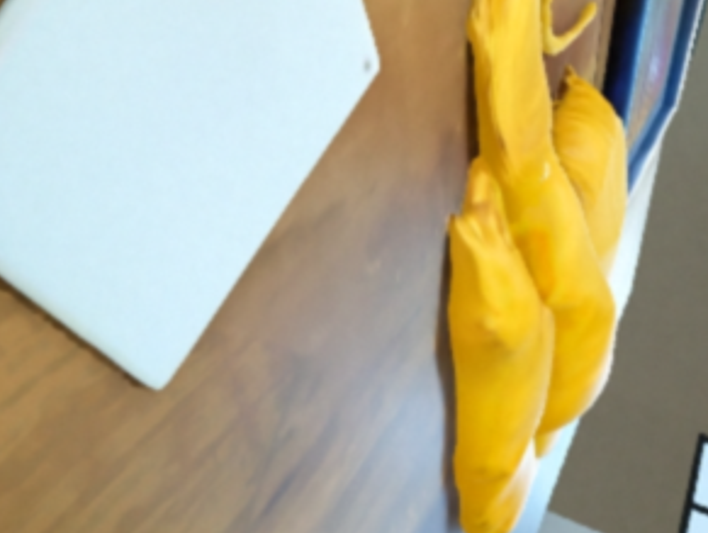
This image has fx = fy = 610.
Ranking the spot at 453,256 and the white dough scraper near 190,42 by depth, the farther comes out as the spot at 453,256.
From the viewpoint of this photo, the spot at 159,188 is 16.0 centimetres away.
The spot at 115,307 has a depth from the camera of 15.8 centimetres.
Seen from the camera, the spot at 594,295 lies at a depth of 37.8 centimetres.
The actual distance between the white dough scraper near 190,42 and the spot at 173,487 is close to 13.4 centimetres.
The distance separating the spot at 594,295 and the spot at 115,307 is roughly 30.6 centimetres.
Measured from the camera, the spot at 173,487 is 19.8 centimetres away.
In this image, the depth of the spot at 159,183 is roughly 16.0 centimetres.
